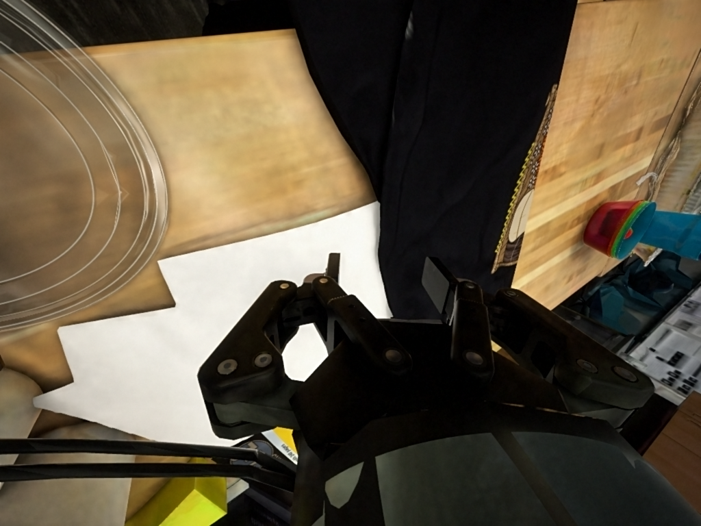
point <324, 205> camera depth: 22.1 cm
point <363, 87> forward distance from tips along the approach axis: 7.1 cm
point <287, 96> distance from fingertips: 14.0 cm
